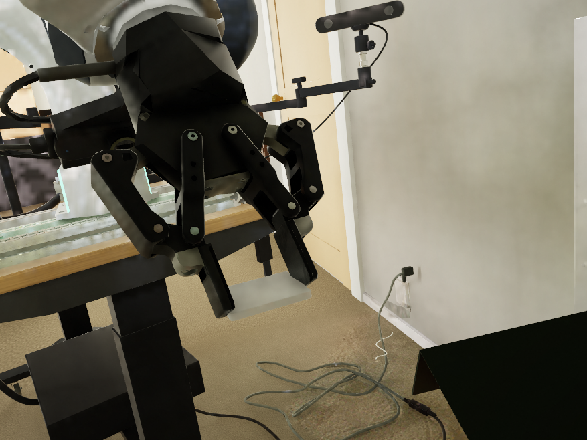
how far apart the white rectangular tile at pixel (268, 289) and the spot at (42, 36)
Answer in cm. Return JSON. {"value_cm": 67.3}
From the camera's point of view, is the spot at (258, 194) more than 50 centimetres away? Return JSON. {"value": false}
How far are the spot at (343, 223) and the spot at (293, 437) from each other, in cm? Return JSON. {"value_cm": 108.8}
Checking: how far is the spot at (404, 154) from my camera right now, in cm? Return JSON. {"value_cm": 161.0}
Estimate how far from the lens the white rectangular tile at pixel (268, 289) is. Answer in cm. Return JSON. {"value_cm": 27.3}
